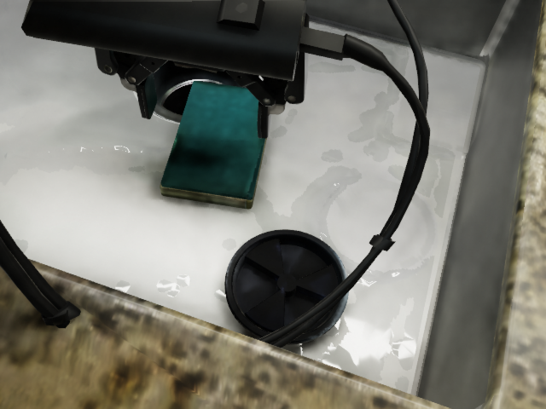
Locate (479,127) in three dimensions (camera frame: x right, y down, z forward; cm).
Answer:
(17.3, -6.5, 48.3)

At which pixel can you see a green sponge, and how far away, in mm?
(204, 152), 471 mm

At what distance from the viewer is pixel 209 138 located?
18.84 inches

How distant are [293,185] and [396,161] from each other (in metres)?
0.092

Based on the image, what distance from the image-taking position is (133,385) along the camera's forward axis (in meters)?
0.234

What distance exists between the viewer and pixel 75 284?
0.257m

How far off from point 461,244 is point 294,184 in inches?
5.72

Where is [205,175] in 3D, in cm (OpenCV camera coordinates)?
(-5.4, -2.3, 45.8)

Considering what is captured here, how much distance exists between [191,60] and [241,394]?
153 mm

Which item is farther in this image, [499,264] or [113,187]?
[113,187]

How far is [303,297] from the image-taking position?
1.372 ft

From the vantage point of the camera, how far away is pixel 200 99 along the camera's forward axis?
0.502 metres

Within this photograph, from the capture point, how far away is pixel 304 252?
43.8 cm

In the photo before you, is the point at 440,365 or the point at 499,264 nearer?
the point at 499,264

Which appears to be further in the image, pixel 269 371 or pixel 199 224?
pixel 199 224

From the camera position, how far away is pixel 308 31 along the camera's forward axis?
273 millimetres

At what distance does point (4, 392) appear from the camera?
0.230 meters

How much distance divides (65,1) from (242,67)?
0.087 m
